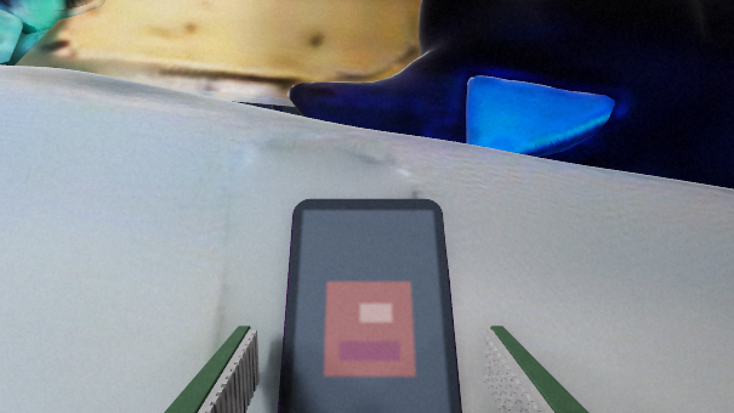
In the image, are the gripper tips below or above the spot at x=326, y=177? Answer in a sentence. The gripper tips appear below the spot at x=326, y=177 in the image.
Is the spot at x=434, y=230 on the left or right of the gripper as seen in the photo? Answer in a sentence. Aligning the TCP with the spot at x=434, y=230 requires a shift to the right.
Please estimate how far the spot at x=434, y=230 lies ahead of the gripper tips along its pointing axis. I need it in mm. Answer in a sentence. The spot at x=434, y=230 lies ahead of the gripper tips, along the gripper axis, by 30 millimeters.
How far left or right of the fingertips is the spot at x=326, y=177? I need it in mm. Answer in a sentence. Centering the tool tip on the spot at x=326, y=177 calls for a sideways translation of 22 millimeters left.
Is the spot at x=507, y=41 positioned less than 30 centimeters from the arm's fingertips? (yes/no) No
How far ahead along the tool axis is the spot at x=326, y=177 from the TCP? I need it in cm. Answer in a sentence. The along-axis distance from the fingertips to the spot at x=326, y=177 works out to 5.5 centimeters.
